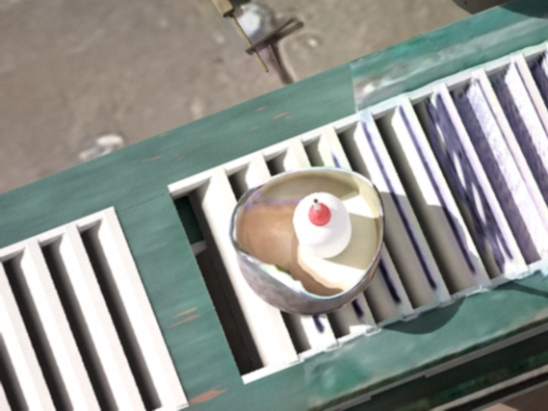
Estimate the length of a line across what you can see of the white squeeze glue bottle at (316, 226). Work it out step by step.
Actual size ≈ 5.4 cm
Opposite edges: (296, 233), (348, 216)
Size in pixels = sqrt((348 - 296)^2 + (233 - 216)^2) = 55 px
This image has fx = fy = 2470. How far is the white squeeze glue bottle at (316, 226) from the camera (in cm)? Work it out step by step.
Distance = focal length * actual size / size in pixels = 2470 * 5.4 / 55 = 242.5 cm
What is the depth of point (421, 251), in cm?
253.2
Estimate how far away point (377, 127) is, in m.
2.592
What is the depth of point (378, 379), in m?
2.505
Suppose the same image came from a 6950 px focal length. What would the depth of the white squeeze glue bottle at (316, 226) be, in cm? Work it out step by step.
Distance = focal length * actual size / size in pixels = 6950 * 5.4 / 55 = 682.4 cm
